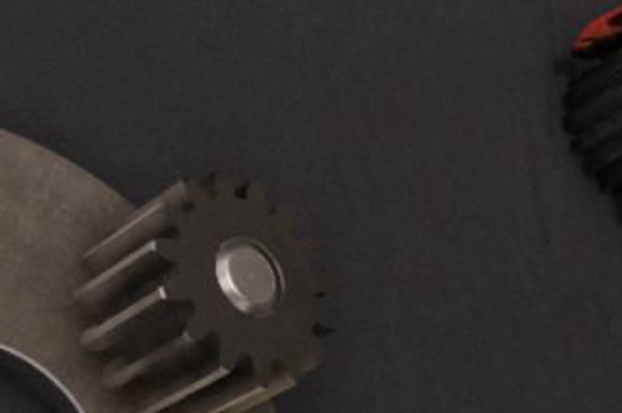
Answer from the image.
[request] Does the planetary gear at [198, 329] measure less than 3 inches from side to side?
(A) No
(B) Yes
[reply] B
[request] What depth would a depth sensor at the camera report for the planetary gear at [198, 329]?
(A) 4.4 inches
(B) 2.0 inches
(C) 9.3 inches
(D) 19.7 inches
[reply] C
